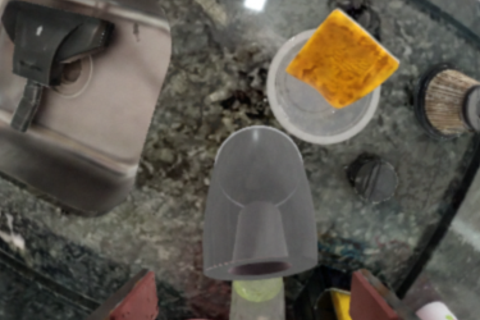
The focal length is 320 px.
- Relative to the gripper, how far over to the left or right is the pleated vacuum filter at pixel 462,109? (in centimetres)
- right by 20.9 cm
- Q: lateral offset of the orange yellow sponge at pixel 360,64 from the end effector's fingertips. (in centimetres)
- right by 9.3 cm
- Find the offset of the small dark gray cap at pixel 376,174 from the fingertip point, expressed in the gripper frame. (in centimetres)
- right by 13.7 cm; up by 3.8 cm; forward by 21.2 cm
- The pleated vacuum filter at pixel 462,109 is how far from the camera? (in centimetres)
- ~26.6 cm
- What distance along the pointing axis separates the jaws from the orange yellow sponge at pixel 360,64? (in centimetres)
- ~13.7 cm
- In the wrist camera's image, what's the vertical gap between the pleated vacuum filter at pixel 462,109 and the gripper's pointing direction? (in centimetres)
- up by 10.8 cm
